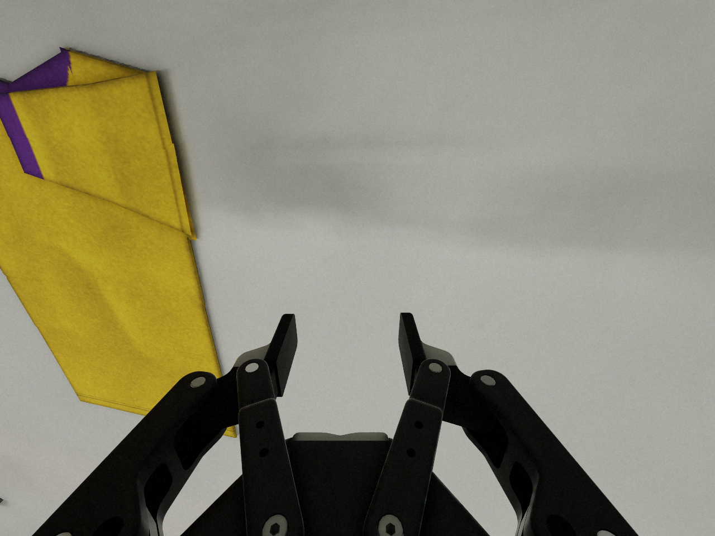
Query: Which lies at the greater depth: the surface at 128,204 or the surface at 486,495? Reply in plain English.
Result: Depth comparison of the surface at 128,204 and the surface at 486,495: the farther is the surface at 486,495.
Query: Which lies at the greater depth: the surface at 352,493 or the surface at 34,234? Reply in plain English.
Result: Depth comparison of the surface at 352,493 and the surface at 34,234: the farther is the surface at 34,234.
Query: Which lies at the greater depth: the surface at 104,359 or the surface at 630,533? Reply in plain English.
Result: Depth comparison of the surface at 104,359 and the surface at 630,533: the farther is the surface at 104,359.
